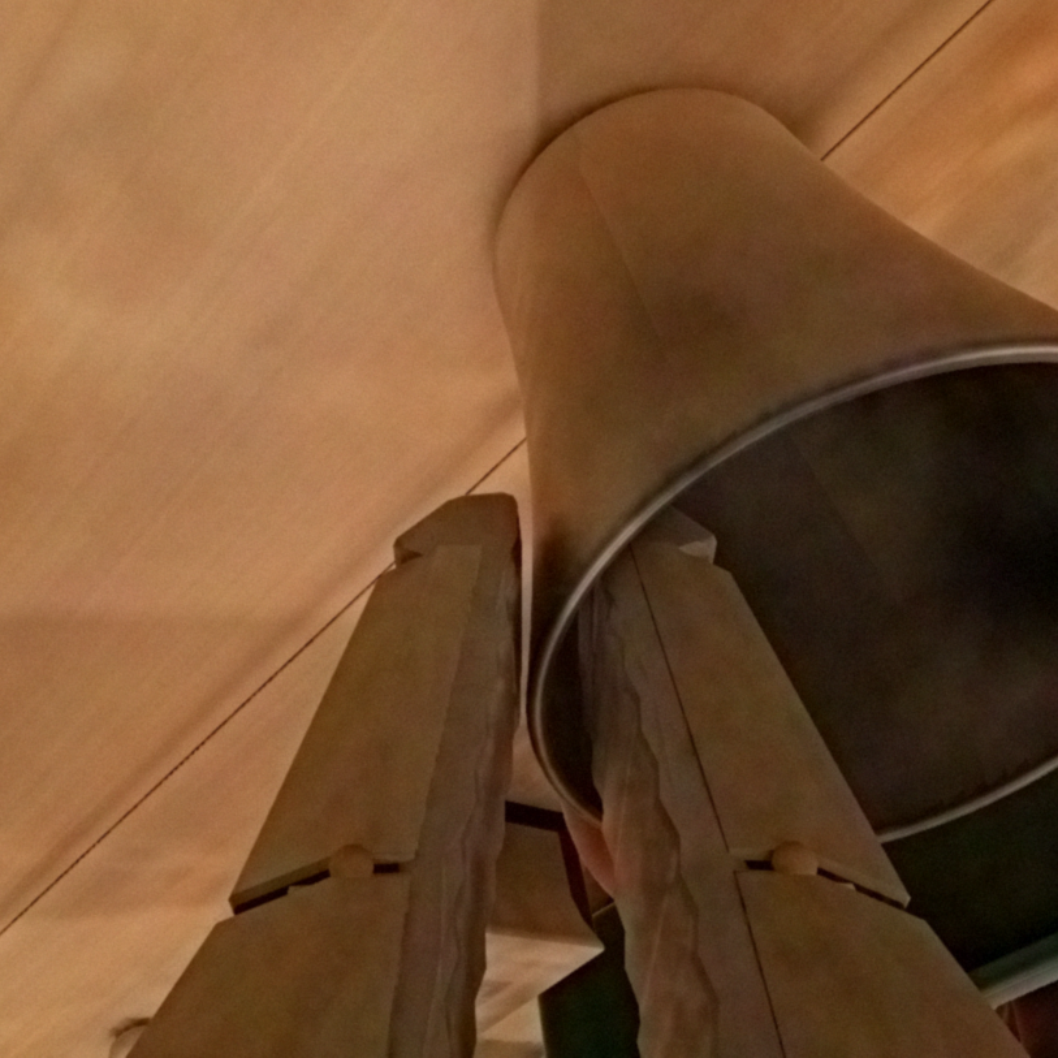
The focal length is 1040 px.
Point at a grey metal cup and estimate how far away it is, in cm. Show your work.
Pixel: (976, 426)
Edges: (863, 195), (911, 833)
Size in pixels = √((911 - 863)² + (833 - 195)²) = 640 px
Actual size ≈ 8.0 cm
Depth = focal length · actual size / size in pixels = 1040 · 8.0 / 640 = 13.0 cm
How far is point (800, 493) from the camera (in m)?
0.165
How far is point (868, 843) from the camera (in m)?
0.080
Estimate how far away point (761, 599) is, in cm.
15.5
